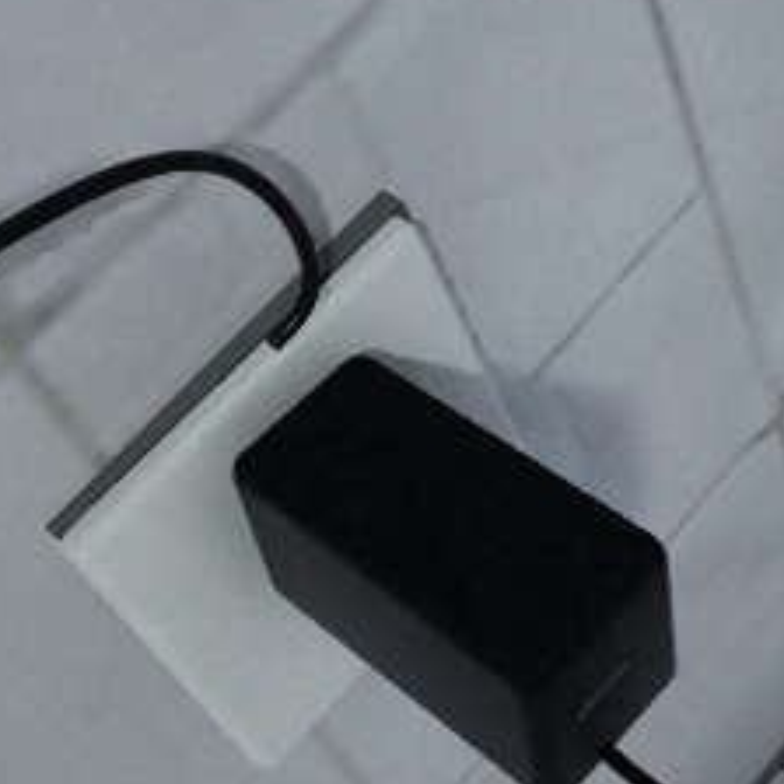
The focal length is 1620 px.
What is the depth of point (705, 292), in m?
0.391
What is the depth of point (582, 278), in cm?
35.6
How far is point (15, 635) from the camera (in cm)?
28.3
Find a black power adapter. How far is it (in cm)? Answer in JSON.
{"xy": [414, 509], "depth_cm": 26.5}
